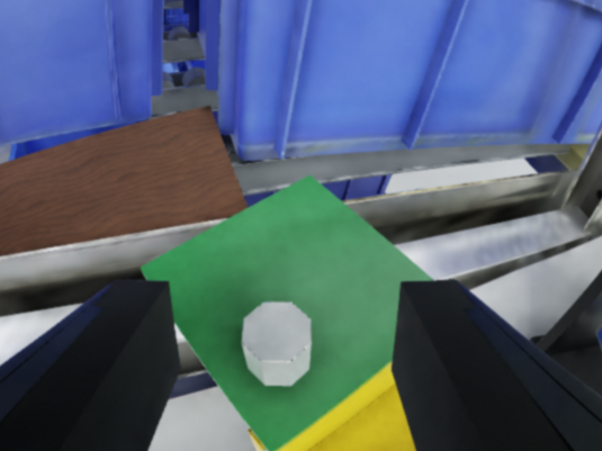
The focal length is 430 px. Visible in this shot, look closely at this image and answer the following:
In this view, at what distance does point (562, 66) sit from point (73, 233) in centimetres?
39.7

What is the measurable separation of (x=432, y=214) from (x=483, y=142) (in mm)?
121

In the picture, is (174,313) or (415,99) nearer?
(174,313)

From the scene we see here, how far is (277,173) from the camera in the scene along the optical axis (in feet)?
1.09

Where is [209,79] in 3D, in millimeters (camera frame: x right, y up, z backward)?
(-74, 120, -331)

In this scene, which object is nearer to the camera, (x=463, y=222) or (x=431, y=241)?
(x=431, y=241)

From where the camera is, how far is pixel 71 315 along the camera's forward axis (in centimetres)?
6.1

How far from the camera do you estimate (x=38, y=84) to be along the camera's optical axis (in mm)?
252

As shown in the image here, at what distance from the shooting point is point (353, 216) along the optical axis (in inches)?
6.60

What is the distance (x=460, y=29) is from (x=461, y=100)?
0.214ft

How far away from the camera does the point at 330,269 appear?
0.494 feet

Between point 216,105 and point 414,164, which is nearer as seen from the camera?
point 414,164

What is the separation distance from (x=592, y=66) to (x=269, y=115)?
0.31 meters

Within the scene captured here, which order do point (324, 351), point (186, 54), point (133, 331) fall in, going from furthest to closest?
point (186, 54)
point (324, 351)
point (133, 331)

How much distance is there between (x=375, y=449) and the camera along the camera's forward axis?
16.2cm

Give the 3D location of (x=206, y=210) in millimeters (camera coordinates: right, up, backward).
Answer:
(-52, 8, -233)

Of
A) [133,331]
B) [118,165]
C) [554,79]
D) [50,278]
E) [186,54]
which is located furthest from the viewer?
[186,54]

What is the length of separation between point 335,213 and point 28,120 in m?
0.25

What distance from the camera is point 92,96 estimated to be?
0.28 meters

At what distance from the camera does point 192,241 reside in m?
0.16

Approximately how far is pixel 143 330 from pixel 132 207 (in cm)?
18.9

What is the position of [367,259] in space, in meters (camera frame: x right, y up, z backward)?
(0.024, -0.012, -0.154)

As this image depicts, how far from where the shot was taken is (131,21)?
250mm
